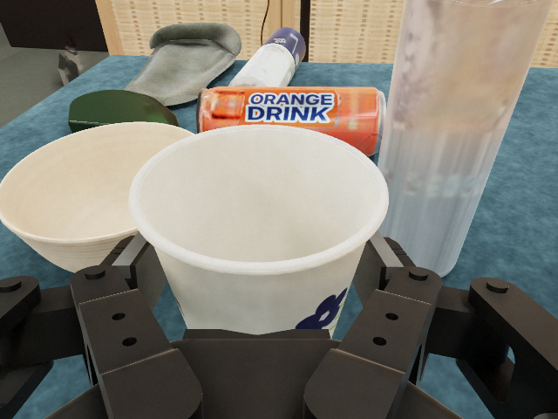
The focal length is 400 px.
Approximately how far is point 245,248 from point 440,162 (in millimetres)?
97

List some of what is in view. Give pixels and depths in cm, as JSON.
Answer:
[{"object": "paper cup", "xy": [227, 226], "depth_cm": 17.0}]

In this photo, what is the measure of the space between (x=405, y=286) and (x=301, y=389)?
1.75 inches

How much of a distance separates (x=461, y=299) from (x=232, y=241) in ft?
0.319

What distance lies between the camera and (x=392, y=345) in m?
0.072

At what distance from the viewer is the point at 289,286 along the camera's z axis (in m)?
0.103

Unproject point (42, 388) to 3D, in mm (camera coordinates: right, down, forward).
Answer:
(-114, 86, 195)

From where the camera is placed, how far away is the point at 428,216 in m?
0.205

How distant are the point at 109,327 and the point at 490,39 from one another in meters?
0.157

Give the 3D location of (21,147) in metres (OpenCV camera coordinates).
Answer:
(-0.236, -0.056, 0.371)

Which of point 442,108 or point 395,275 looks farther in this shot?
point 442,108

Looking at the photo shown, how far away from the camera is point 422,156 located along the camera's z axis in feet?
0.613

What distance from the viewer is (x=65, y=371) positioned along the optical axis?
20.1cm

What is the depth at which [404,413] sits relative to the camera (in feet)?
0.215

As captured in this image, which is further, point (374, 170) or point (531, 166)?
point (531, 166)

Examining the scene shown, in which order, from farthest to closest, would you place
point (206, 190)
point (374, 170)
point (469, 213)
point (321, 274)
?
point (469, 213) → point (206, 190) → point (374, 170) → point (321, 274)

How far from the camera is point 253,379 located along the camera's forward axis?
0.072 meters

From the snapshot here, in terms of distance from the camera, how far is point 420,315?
0.081 metres
